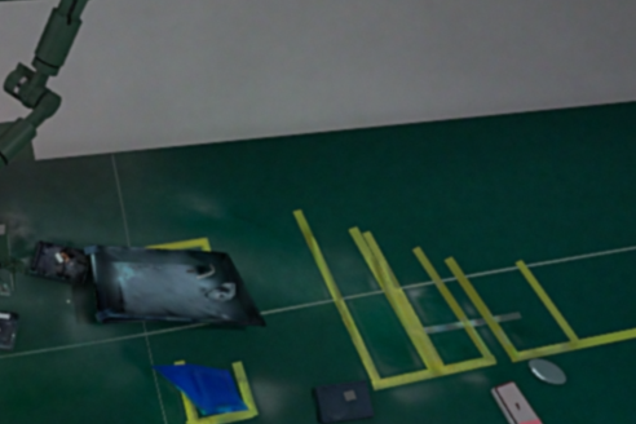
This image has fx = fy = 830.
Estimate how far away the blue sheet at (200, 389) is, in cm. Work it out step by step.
Actual size ≈ 12.9 cm
Edges: (198, 365), (202, 413)
Size in pixels = √((202 − 198)² + (413 − 365)²) = 48 px
Distance from the camera = focal length × actual size ÷ size in pixels = 830 × 12.9 ÷ 48 = 223.1 cm
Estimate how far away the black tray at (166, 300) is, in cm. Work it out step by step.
Actual size ≈ 40.8 cm
Edges: (94, 282), (246, 287)
Size in pixels = √((246 − 94)² + (287 − 282)²) = 152 px
Distance from the camera = focal length × actual size ÷ size in pixels = 830 × 40.8 ÷ 152 = 222.8 cm
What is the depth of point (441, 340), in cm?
243.1
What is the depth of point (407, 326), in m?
2.43
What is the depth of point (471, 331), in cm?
246.6
